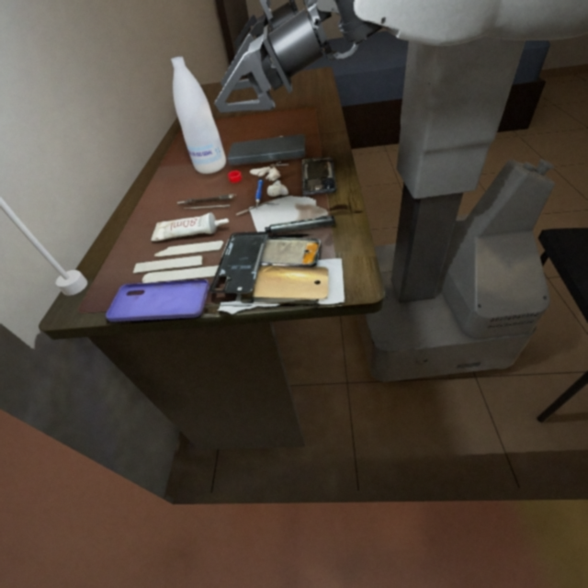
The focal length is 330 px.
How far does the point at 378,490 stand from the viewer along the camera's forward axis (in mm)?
982

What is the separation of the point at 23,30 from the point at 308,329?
1.161m

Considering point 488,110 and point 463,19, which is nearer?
point 463,19

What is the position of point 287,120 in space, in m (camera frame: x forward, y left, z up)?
(1.040, 0.021, 0.540)

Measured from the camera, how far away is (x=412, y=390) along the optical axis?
1176 mm

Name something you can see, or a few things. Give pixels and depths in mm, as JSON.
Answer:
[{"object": "gold phone back plate", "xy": [265, 286], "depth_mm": 539}, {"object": "white plastic bottle", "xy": [199, 142], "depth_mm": 791}, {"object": "open black phone", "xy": [315, 185], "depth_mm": 738}, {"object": "black phone back cover", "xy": [239, 265], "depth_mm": 575}, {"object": "purple phone case", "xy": [170, 297], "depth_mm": 562}]

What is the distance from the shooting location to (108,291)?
595mm

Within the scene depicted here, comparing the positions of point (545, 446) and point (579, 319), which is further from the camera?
point (579, 319)

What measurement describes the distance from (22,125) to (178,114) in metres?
0.297

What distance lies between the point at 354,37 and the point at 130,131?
753 millimetres

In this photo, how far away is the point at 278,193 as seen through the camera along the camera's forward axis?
2.408 feet

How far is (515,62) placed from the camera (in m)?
0.614

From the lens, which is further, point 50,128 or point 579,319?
point 579,319

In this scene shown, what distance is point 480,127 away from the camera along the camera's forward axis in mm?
696

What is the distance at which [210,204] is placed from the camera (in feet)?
2.479

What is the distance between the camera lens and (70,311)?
0.574 m

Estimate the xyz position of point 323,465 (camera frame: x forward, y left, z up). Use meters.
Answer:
(1.046, -0.094, -0.537)

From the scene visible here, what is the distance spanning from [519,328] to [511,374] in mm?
284
